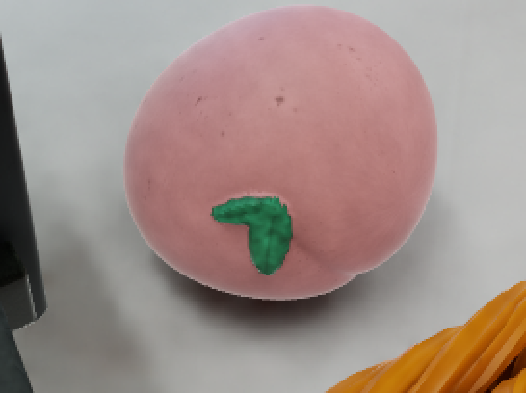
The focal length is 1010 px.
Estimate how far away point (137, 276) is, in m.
0.231
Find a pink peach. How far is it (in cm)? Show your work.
Location: (297, 118)
Edges: (137, 229), (425, 84)
Span in pixels = sqrt((425 - 137)^2 + (229 - 84)^2) = 322 px
Physical span ≈ 6.5 cm
Distance = focal length * physical span / span in pixels = 1010 * 6.5 / 322 = 20.4 cm
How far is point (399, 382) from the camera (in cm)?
10.1
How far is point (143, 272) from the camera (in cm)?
23.2
